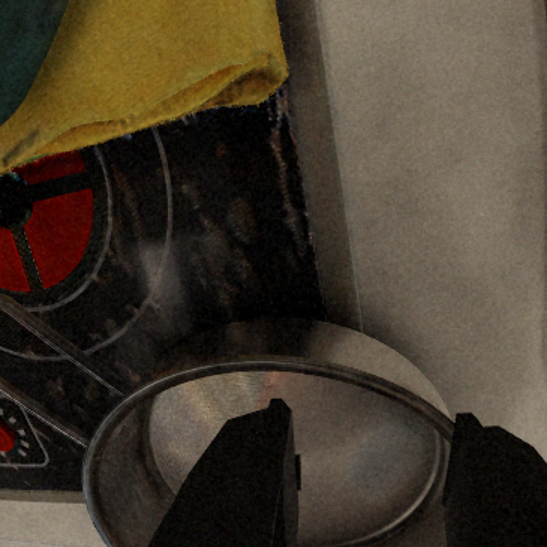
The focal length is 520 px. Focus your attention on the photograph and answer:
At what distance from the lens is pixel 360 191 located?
0.115m

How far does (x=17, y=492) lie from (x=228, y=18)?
0.169m

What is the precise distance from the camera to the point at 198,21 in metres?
0.091

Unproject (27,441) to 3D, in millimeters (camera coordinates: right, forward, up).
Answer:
(-82, 152, -53)

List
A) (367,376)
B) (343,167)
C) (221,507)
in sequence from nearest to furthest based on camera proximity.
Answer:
(221,507) < (367,376) < (343,167)

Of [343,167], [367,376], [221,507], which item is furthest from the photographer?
[343,167]

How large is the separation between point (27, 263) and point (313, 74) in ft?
0.280

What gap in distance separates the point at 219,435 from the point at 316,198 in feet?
0.192

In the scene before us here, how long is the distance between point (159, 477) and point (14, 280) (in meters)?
0.070

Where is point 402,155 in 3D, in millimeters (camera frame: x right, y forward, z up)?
(28, 111, 27)

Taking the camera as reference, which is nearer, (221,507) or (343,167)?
(221,507)

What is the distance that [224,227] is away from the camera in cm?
11.8

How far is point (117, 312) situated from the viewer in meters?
0.129

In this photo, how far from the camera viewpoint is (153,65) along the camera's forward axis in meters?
0.098

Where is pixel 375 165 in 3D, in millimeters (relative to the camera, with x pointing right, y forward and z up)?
(22, 112, 24)

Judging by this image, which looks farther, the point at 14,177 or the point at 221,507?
the point at 14,177

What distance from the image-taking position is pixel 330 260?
0.117 meters

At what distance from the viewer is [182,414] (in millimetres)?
135

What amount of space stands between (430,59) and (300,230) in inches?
1.87

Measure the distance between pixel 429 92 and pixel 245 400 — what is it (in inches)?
3.44

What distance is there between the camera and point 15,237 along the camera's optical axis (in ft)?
0.410

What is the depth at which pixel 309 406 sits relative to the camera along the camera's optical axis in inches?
5.13
